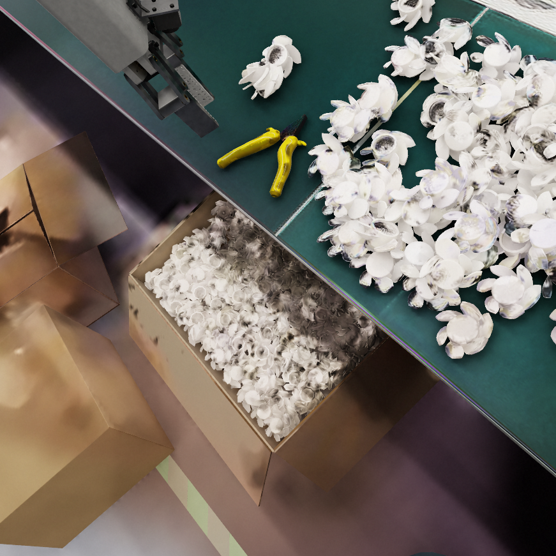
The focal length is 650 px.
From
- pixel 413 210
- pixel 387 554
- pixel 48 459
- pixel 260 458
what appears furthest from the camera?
pixel 48 459

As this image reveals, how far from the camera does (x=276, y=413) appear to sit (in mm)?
1098

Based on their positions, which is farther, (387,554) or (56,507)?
(56,507)

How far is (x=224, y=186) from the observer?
2.476 feet

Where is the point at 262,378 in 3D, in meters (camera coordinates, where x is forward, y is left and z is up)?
(1.140, 0.027, -0.178)

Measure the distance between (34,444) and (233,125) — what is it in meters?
0.87

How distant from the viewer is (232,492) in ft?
4.55

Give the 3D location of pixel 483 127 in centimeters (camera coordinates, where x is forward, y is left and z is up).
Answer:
(64.1, -20.3, 14.9)

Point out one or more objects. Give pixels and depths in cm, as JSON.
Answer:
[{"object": "white fan", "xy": [496, 107], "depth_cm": 61.1}]

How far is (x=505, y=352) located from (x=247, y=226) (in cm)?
80.1

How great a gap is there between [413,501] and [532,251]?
2.713 ft

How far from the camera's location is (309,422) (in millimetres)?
1043

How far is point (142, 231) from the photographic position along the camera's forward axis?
70.78 inches

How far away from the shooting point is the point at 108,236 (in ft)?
5.02

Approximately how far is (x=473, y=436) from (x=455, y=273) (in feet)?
2.56

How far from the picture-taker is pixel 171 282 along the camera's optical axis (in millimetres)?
1287

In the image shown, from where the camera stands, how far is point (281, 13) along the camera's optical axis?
836mm

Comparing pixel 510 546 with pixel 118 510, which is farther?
pixel 118 510
